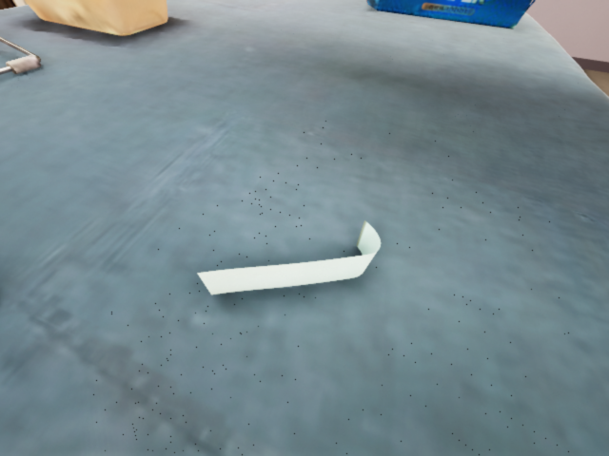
The distance between the lens and the spot at pixel <402, 344> is 0.086 m.
In this image, the depth of the spot at pixel <44, 21> is roughly 0.261 m.
The camera sees the spot at pixel <62, 289> at a depth of 0.080 m.
The distance between the lens and the spot at pixel <73, 260> is 0.088 m.
Along the camera's viewing axis, the spot at pixel <158, 273> is 0.089 m out.
